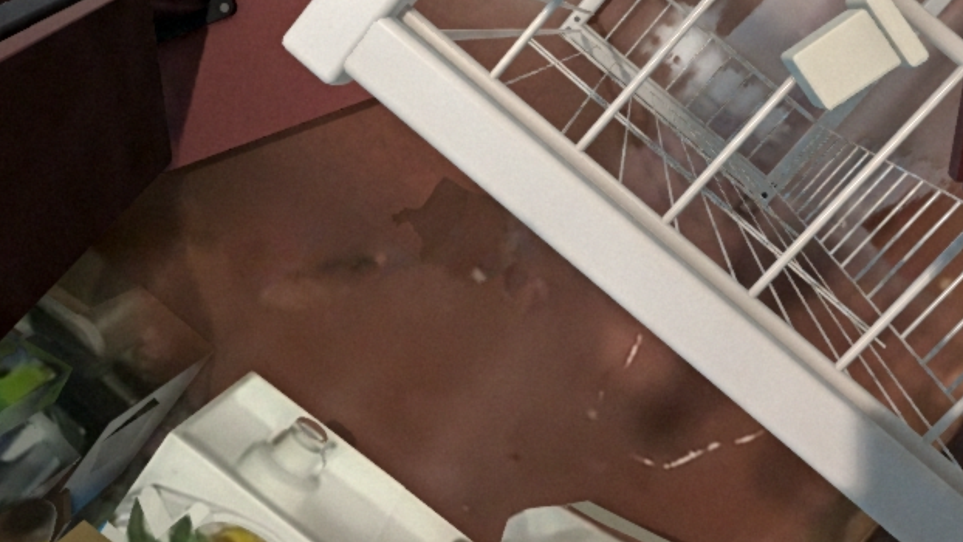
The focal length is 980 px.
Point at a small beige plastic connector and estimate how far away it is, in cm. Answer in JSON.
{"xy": [833, 72], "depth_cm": 21.5}
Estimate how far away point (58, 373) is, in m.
0.92
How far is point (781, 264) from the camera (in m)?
0.24
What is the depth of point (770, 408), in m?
0.24
